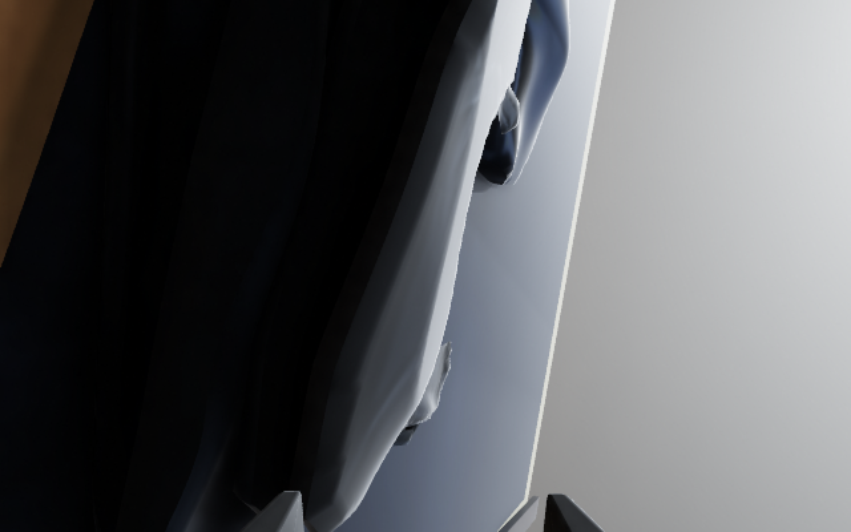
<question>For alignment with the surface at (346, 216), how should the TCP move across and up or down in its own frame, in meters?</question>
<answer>To center the surface at (346, 216) on the tool axis, the gripper moves 0.023 m left and 0.021 m up.</answer>
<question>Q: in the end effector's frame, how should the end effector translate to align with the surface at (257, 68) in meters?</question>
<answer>Move 0.046 m left and 0.062 m up to align with the surface at (257, 68).</answer>
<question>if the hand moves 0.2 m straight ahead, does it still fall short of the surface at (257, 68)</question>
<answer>nope</answer>
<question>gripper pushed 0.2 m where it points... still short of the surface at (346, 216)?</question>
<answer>nope</answer>
